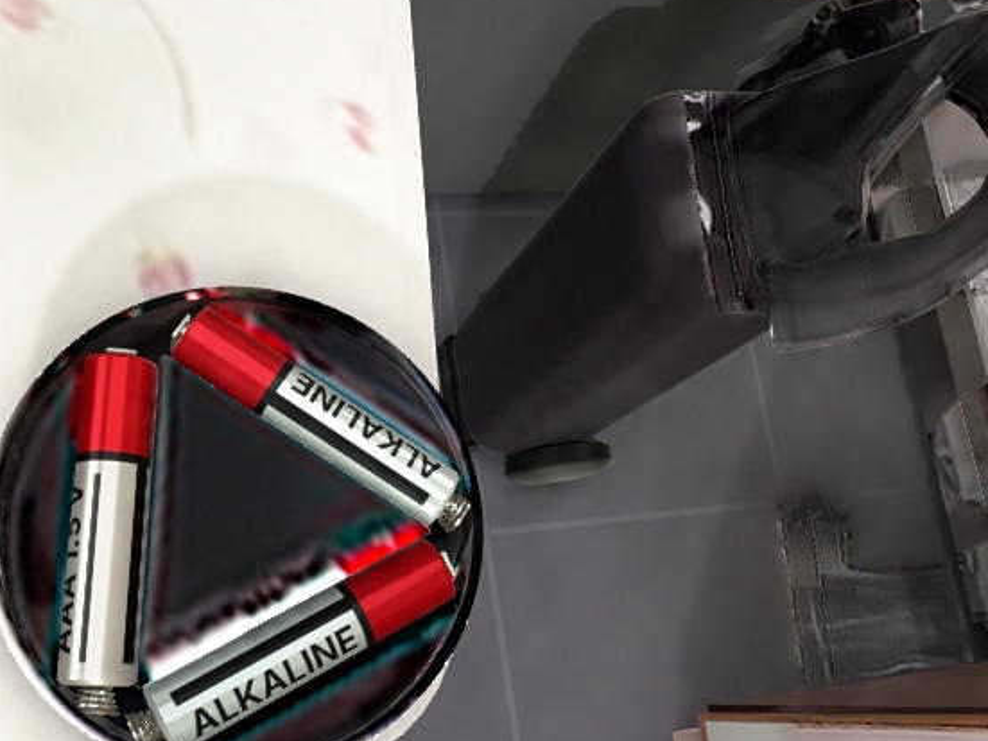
Q: Camera-to-black upright appliance range? No need to be exact.
A: approximately 80 centimeters
Q: Report the longest visible dimension of the battery at [377, 442]. No need to be exact.
A: approximately 4 centimeters
Q: What distance separates the round puck light at [230, 546] from the camera? No need to be exact.
A: approximately 14 centimeters
